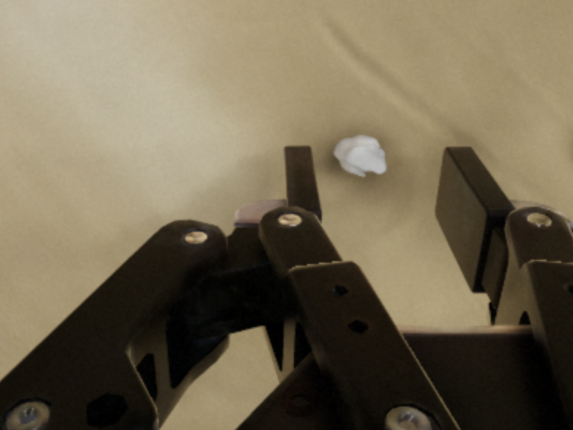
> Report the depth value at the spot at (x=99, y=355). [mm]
~91 millimeters.
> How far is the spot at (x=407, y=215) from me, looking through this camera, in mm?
~194 millimeters.
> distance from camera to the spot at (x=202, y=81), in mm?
~171 millimeters.
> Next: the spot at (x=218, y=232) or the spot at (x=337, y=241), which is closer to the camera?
The spot at (x=218, y=232).
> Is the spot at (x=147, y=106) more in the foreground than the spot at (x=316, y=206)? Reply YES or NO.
NO.
